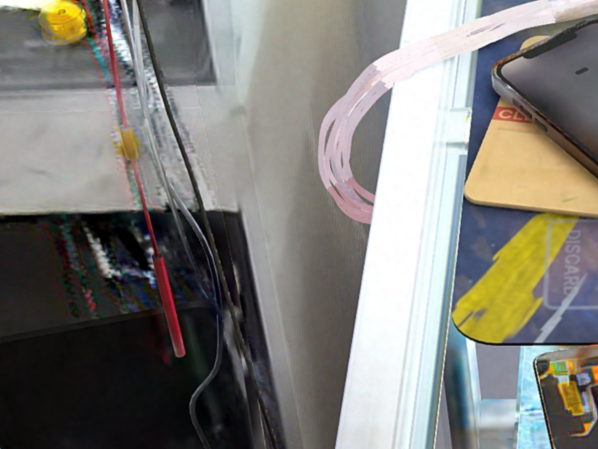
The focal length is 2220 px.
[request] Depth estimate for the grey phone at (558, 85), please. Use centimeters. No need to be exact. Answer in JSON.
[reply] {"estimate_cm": 110}
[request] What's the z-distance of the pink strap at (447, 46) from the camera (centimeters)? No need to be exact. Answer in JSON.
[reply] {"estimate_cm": 115}
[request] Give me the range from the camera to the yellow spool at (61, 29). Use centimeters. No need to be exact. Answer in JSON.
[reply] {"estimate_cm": 171}
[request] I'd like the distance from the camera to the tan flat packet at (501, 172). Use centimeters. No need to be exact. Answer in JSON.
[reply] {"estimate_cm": 108}
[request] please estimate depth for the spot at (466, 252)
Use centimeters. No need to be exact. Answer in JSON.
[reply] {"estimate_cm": 104}
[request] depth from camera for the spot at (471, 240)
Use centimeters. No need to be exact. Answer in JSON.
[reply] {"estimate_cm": 105}
